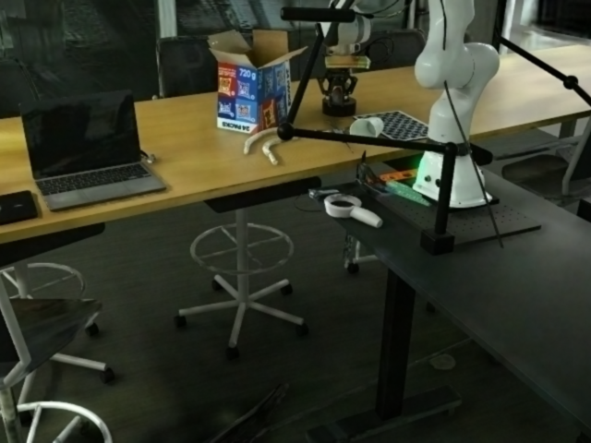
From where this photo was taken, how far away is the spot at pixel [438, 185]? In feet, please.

5.9

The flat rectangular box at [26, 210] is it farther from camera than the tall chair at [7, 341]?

yes

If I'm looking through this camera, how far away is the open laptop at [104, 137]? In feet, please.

6.3

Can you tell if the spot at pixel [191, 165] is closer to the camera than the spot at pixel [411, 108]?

yes

